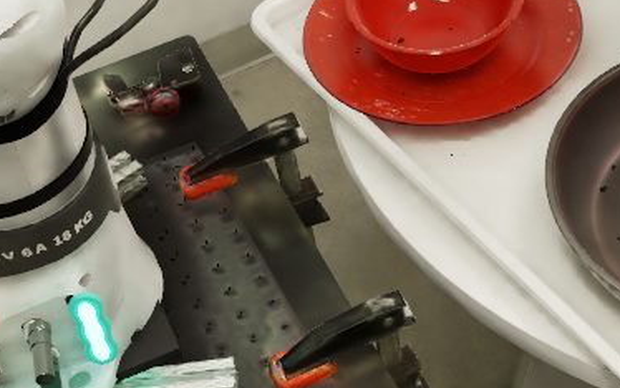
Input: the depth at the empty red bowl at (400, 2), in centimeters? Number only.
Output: 135.5
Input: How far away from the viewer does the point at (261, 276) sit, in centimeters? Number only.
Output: 106.9
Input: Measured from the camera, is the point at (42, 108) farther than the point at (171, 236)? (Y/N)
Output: N
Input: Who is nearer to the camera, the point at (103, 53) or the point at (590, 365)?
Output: point at (590, 365)
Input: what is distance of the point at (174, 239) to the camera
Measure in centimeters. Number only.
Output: 110.5
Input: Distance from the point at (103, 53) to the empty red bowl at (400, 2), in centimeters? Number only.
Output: 100.5
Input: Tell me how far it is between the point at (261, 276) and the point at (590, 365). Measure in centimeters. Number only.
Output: 25.9
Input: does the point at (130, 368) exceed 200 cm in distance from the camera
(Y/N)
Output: N
